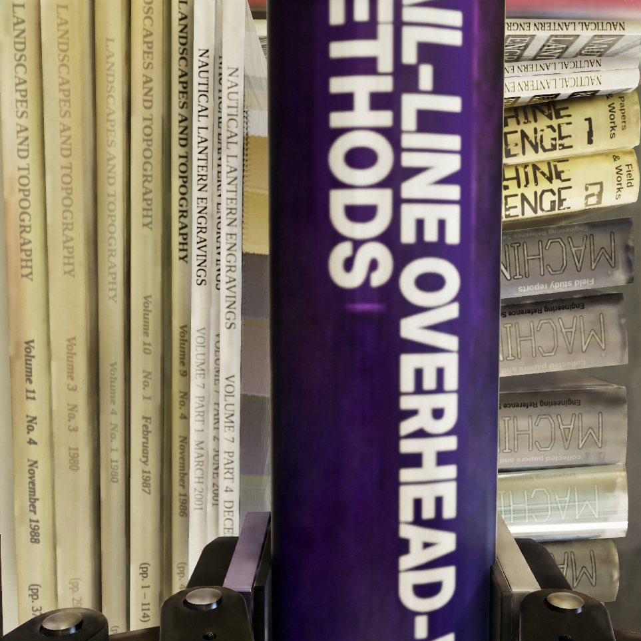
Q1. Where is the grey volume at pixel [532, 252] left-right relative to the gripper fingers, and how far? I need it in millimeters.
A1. right by 95 mm

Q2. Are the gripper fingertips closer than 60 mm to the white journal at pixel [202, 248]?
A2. no

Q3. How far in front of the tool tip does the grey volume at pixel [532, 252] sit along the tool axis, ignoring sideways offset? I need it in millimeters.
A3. 263 mm

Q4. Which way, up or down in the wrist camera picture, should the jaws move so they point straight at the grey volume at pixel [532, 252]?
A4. up

